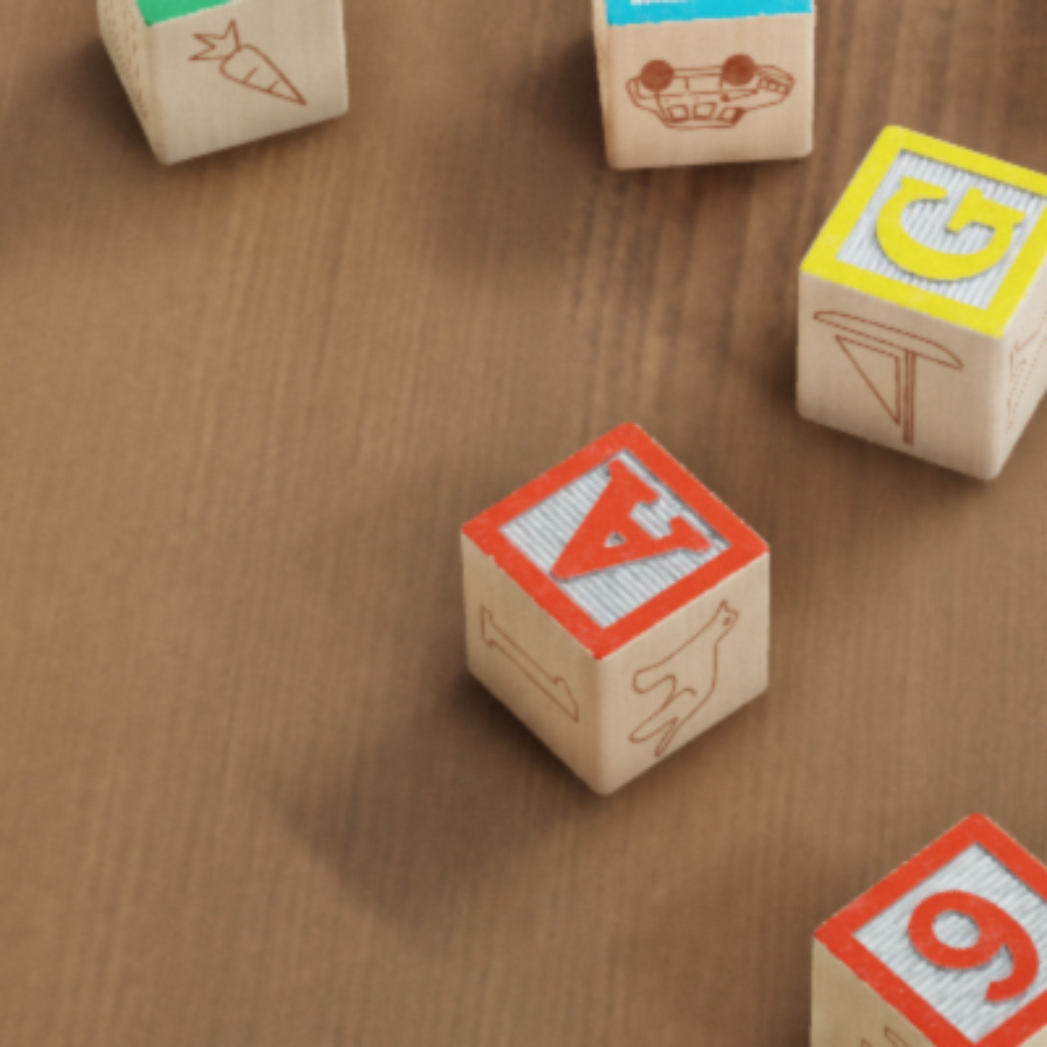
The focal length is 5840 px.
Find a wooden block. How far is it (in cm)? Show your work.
Position in the image: (912, 249)
Edges: (888, 447), (986, 154)
Apparent size = sqrt((986 - 888)^2 + (447 - 154)^2) = 309 px
Real size ≈ 4.2 cm
Distance from the camera = focal length * real size / apparent size = 5840 * 4.2 / 309 = 79.4 cm
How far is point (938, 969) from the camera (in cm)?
71.0
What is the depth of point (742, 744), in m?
0.769
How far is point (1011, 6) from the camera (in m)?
0.853
